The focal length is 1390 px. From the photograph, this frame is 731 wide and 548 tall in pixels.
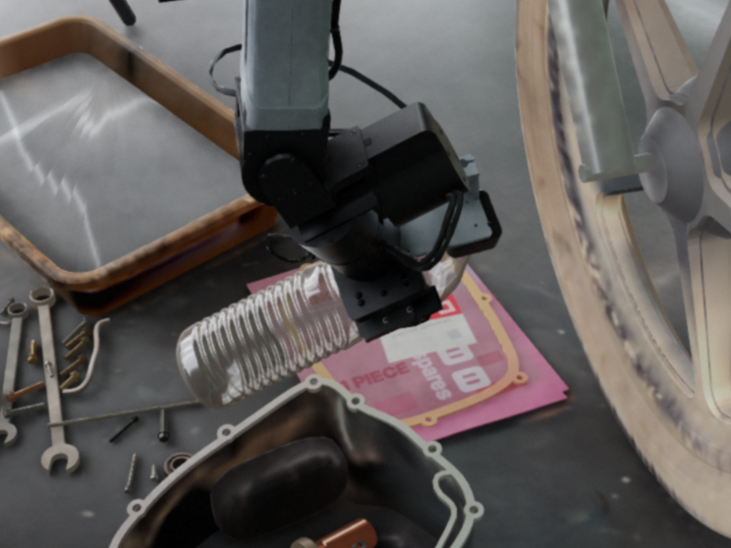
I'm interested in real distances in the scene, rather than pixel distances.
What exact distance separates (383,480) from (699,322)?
28.4 cm

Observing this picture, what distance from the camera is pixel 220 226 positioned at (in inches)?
54.15

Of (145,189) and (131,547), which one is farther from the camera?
(145,189)

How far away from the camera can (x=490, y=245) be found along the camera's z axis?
1063 mm

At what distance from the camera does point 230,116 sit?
147.1 cm

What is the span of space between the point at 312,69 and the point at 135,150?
64.7cm

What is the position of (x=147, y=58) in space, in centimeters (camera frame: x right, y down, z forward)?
(-24.5, -24.2, 156.0)

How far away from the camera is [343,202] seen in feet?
3.155

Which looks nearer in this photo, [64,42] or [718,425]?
[718,425]

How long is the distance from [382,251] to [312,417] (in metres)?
0.174

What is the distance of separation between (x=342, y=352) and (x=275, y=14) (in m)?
0.501

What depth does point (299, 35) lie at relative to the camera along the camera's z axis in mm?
864

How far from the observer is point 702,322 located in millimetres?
1054

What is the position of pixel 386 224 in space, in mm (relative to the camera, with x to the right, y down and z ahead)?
(16, -37, 1024)

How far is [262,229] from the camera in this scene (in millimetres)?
1431

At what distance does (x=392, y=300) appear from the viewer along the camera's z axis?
3.443ft

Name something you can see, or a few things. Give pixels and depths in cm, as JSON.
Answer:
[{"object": "clear plastic bottle", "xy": [255, 329], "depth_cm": 114.1}, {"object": "wrench", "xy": [8, 429], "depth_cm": 122.5}, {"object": "oil drain tray", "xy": [136, 179], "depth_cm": 145.3}]

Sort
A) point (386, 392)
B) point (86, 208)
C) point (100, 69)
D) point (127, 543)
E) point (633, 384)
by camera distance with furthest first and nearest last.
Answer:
point (100, 69) > point (86, 208) > point (386, 392) > point (633, 384) > point (127, 543)
